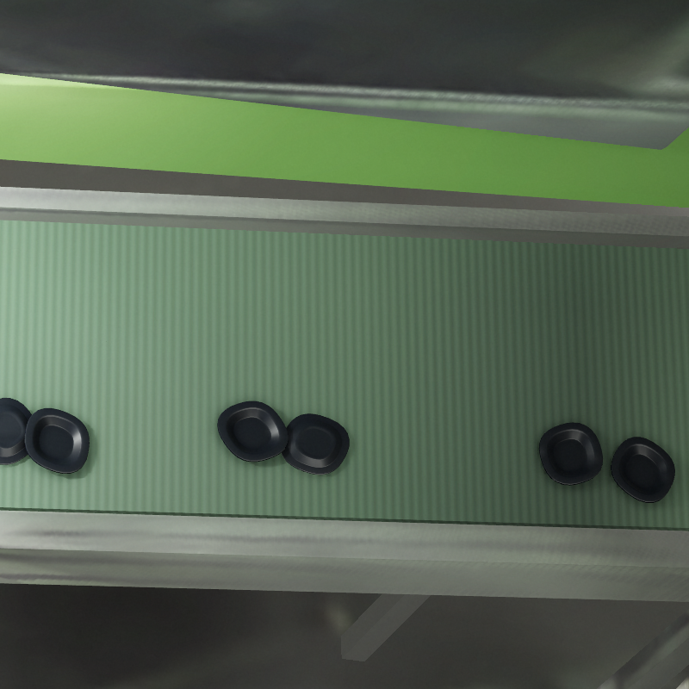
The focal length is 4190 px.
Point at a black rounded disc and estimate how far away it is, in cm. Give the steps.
Location: (657, 469)
Edge pixels: (615, 451), (670, 488)
Apparent size = √((670 - 615)² + (488 - 451)²) = 66 px
Real size ≈ 6.3 cm
Distance = focal length · real size / apparent size = 4190 · 6.3 / 66 = 400.0 cm
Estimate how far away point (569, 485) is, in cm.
399.1
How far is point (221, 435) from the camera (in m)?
3.949
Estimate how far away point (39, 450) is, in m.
3.910
